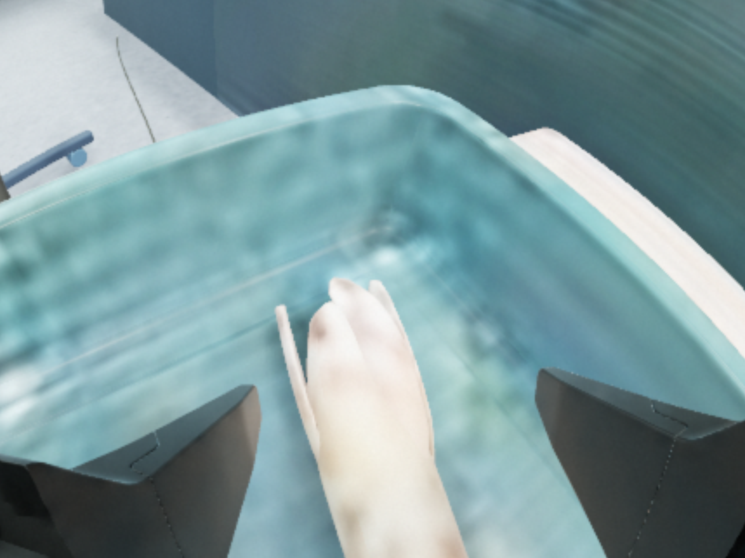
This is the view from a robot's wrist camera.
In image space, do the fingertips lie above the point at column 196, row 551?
Yes.
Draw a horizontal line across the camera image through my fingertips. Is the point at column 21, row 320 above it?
Yes.
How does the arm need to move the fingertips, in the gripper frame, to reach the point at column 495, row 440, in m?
Right 0.039 m, then down 0.037 m, then forward 0.031 m.
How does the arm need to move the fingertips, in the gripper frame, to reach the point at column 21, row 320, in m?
Left 0.134 m, then up 0.012 m, then forward 0.022 m.
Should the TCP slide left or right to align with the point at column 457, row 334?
Right.
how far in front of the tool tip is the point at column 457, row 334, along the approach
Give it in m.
0.071 m.
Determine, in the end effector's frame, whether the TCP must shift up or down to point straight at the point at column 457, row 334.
Down.
